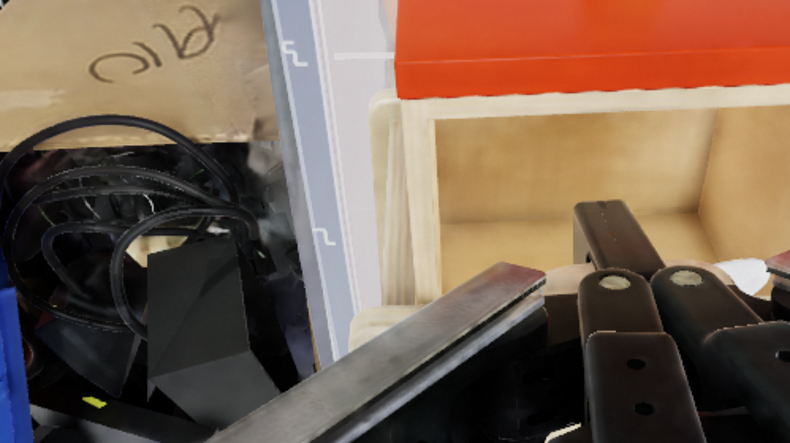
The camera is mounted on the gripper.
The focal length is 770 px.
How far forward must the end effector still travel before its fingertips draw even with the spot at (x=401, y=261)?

Around 4.2 centimeters forward.

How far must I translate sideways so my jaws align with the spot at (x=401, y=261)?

I'd say 4.7 centimeters left.

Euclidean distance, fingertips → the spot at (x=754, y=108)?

9.8 centimeters in a straight line.

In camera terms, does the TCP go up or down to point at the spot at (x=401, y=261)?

Direction: down.

